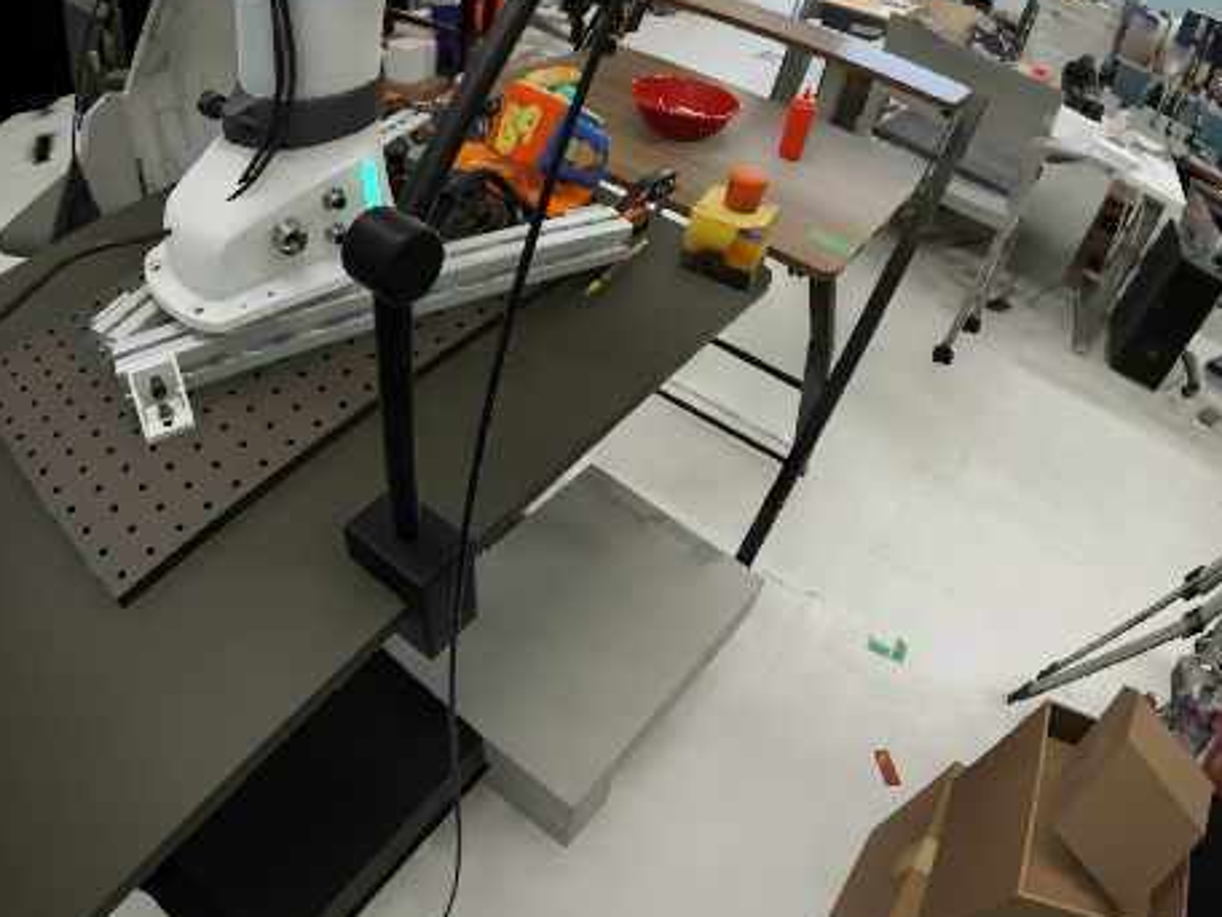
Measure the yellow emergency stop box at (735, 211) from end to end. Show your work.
Actual size ≈ 11.8 cm
Edges: (713, 281), (751, 166)
Size in pixels = √((751 − 713)² + (281 − 166)²) = 121 px
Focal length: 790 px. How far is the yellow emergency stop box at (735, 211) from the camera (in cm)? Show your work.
Depth = focal length × actual size ÷ size in pixels = 790 × 11.8 ÷ 121 = 77.0 cm
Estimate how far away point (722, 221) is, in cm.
71.7
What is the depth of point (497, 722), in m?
0.925
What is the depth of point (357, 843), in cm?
77.2
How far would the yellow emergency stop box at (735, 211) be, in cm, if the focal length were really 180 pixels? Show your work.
Depth = focal length × actual size ÷ size in pixels = 180 × 11.8 ÷ 121 = 17.6 cm
